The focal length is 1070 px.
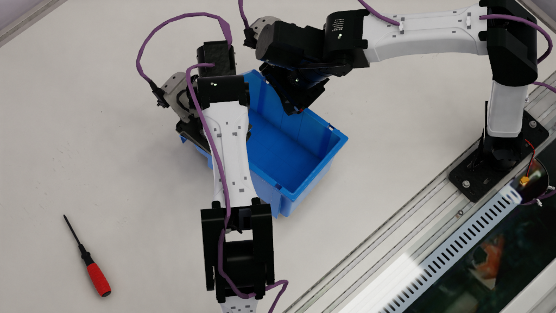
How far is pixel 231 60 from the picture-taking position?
1604 mm

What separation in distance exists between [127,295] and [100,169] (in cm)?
23.3

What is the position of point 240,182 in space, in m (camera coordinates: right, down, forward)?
(-0.049, 0.034, 1.404)

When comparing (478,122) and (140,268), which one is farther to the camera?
(478,122)

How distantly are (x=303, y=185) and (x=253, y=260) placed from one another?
0.343 meters

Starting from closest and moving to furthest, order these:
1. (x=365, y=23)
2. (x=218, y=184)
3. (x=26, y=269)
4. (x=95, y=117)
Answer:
(x=218, y=184), (x=365, y=23), (x=26, y=269), (x=95, y=117)

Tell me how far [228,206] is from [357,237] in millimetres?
509

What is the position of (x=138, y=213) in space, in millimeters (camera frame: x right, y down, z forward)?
(-239, 98, 1836)

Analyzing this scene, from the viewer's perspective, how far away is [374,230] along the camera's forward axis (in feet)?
6.051

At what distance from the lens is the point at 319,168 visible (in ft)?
5.705

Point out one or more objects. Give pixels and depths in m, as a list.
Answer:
- screwdriver (92, 269): 1.771 m

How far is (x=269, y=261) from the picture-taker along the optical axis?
1.396m

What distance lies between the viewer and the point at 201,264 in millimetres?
1805

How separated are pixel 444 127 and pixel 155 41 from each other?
55.0 cm

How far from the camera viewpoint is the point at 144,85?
193.6 cm

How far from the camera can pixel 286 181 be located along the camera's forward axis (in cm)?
184.5

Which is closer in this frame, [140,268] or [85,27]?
[140,268]

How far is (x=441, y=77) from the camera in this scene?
1972mm
